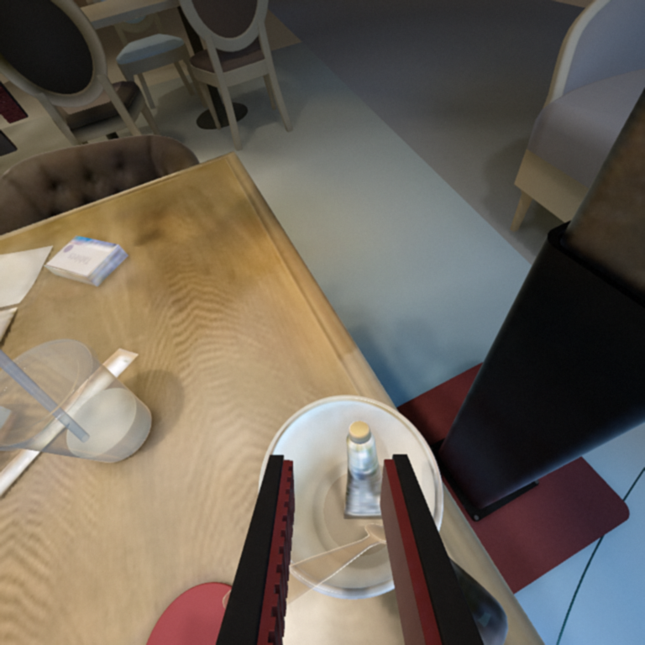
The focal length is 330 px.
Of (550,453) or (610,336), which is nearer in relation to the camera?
(610,336)

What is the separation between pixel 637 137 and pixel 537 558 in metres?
0.874

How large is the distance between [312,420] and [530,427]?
0.378 metres

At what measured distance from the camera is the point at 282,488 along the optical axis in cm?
9.4

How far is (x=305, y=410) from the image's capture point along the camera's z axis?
18.4cm

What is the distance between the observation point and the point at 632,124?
0.208 metres

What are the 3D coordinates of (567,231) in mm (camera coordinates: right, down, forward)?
(212, -79, 282)

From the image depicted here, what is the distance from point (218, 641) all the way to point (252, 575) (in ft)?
0.039

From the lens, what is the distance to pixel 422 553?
7.7 centimetres

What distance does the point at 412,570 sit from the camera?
0.074 metres

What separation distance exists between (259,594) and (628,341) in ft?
1.064

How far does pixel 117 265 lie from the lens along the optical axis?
50.1cm

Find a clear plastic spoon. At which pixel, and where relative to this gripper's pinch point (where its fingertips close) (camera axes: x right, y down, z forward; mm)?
(302, 583), offset (-13, 48, 20)

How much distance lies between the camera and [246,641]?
6.2 cm

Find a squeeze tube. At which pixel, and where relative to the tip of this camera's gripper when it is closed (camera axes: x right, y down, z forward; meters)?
[364,496], offset (0.025, 0.070, 0.126)

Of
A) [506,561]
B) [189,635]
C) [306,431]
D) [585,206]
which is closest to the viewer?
[306,431]

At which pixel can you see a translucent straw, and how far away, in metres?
(28, 383), 0.244 metres

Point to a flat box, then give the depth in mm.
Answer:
(69,260), 492 mm

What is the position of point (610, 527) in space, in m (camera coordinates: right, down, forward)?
(0.654, 0.465, 0.740)

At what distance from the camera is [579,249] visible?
0.275 m

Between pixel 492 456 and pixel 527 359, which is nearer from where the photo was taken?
pixel 527 359
